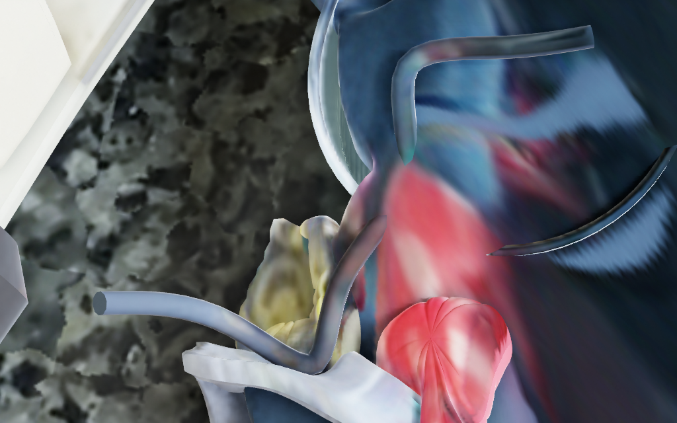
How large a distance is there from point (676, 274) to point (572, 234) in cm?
2.3

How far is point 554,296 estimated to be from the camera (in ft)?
1.71

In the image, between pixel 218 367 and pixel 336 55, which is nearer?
pixel 218 367

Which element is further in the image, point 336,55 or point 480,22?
point 336,55

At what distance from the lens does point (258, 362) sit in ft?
1.68

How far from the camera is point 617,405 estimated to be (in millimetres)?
525

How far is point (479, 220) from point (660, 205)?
0.04m

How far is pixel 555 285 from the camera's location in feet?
1.71

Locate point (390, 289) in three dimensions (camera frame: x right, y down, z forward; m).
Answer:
(0.010, 0.015, 0.521)

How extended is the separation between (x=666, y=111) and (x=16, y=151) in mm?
123

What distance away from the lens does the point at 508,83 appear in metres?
0.52

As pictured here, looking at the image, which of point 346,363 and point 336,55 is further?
point 336,55

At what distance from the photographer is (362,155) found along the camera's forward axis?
1.712ft

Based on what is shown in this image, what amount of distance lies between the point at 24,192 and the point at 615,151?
112mm

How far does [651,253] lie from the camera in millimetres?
525

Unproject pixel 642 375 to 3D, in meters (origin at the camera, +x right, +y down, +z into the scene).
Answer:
(0.058, 0.031, 0.525)

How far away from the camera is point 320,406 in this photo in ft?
1.68

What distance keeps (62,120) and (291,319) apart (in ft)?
0.20

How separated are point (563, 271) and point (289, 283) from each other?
0.05 m

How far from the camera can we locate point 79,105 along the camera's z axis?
1.685ft

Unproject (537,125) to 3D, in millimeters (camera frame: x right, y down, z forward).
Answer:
(38, -16, 521)
